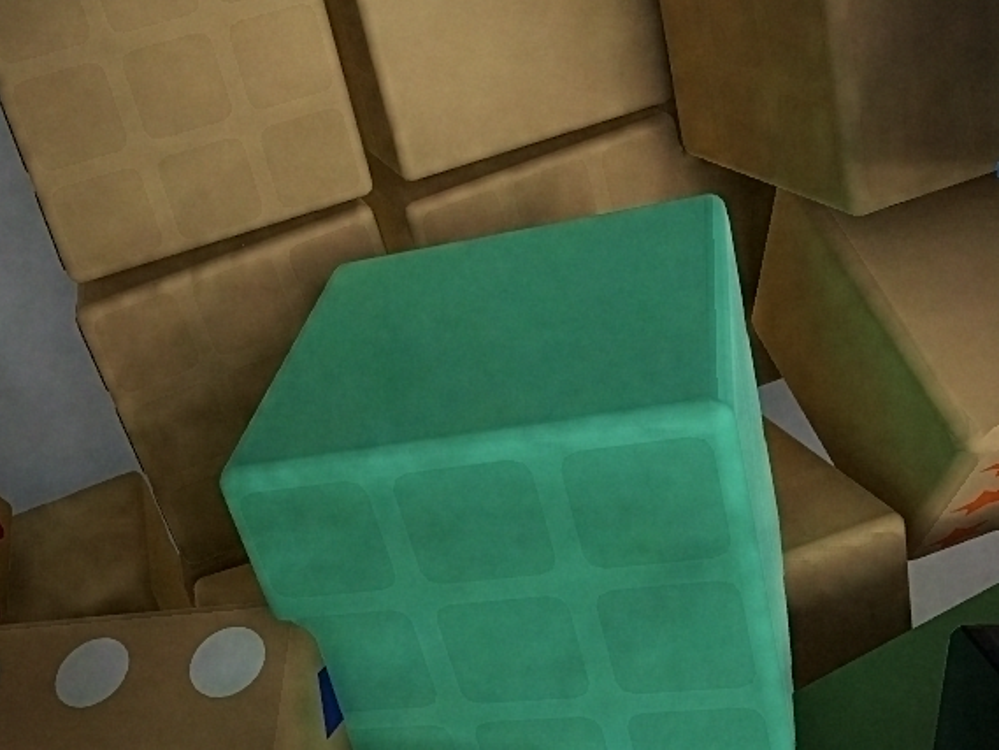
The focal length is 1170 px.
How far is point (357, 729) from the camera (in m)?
0.15
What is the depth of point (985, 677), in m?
0.08
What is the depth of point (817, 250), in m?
0.18
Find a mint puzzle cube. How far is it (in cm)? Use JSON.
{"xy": [466, 515], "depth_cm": 13.0}
